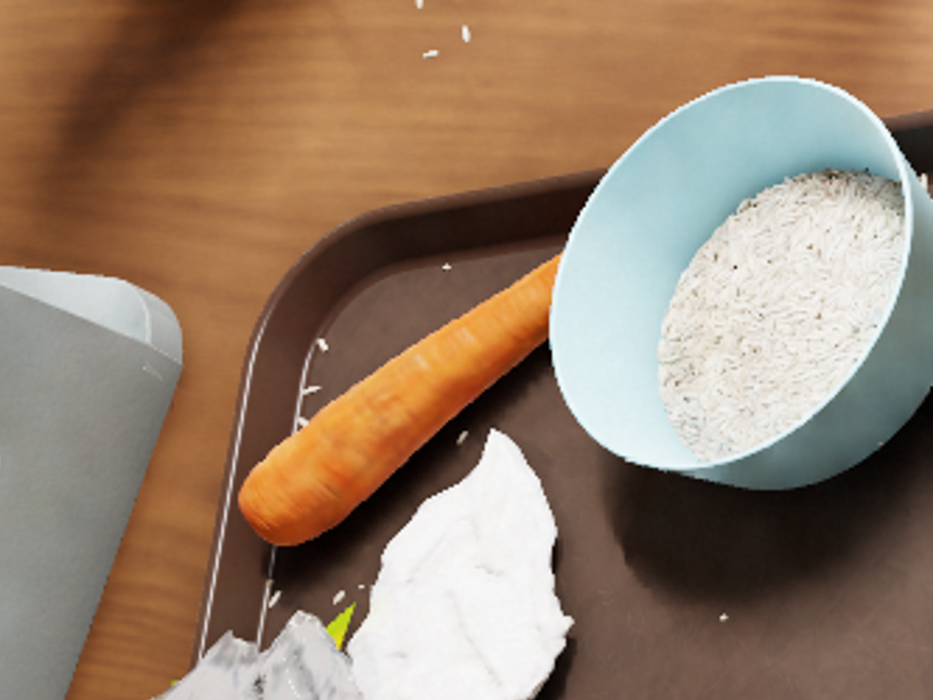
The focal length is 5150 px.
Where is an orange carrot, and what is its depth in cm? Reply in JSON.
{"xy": [334, 460], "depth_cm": 154.1}
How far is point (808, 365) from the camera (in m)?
1.448
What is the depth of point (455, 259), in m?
1.576
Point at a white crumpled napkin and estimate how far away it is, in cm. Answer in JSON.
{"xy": [491, 639], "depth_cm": 148.7}
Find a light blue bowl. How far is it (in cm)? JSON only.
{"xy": [648, 242], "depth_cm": 149.1}
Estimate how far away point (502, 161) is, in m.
1.585
